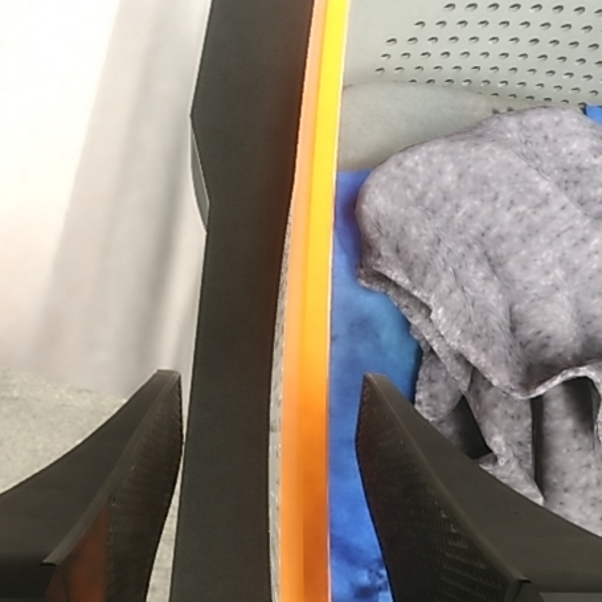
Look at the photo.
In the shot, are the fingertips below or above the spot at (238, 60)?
below
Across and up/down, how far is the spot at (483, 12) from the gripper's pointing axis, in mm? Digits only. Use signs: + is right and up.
[97, 93]
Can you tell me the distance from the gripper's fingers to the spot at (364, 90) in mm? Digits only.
196
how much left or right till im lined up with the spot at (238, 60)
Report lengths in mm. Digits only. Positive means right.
-21
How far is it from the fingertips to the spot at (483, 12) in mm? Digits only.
214
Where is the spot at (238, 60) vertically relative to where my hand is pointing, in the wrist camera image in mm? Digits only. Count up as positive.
73
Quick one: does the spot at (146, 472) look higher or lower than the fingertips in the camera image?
lower
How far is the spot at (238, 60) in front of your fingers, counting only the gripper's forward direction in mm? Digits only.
287
